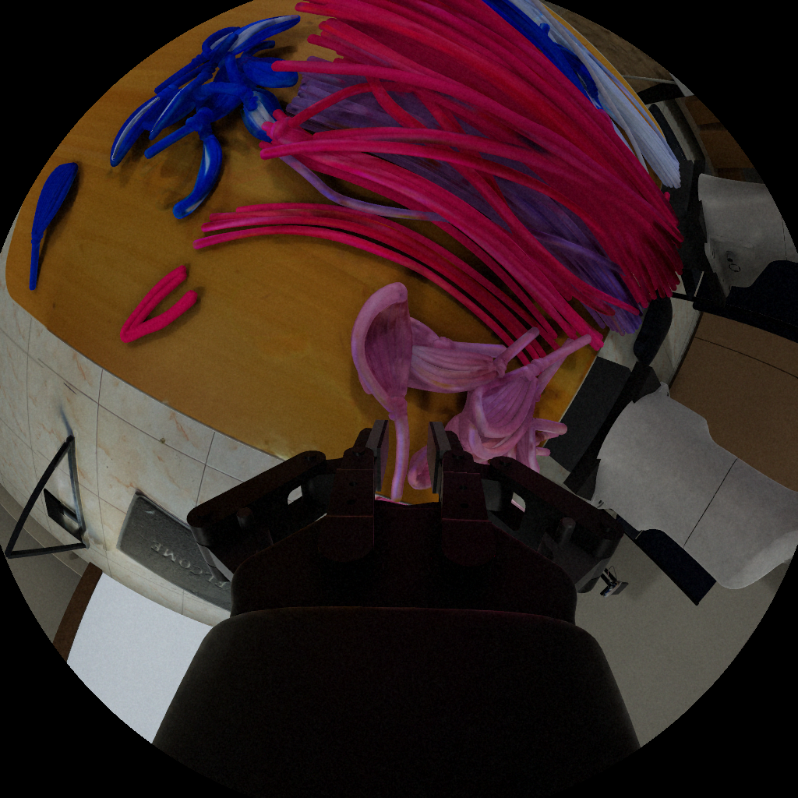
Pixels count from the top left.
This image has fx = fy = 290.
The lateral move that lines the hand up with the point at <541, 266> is eight centimetres to the right.
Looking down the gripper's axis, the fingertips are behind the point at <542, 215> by three centimetres.
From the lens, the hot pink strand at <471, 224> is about thirteen centimetres away.
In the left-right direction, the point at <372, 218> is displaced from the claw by two centimetres to the left.
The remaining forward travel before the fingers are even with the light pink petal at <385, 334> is three centimetres.
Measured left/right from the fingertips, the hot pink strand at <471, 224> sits three centimetres to the right.
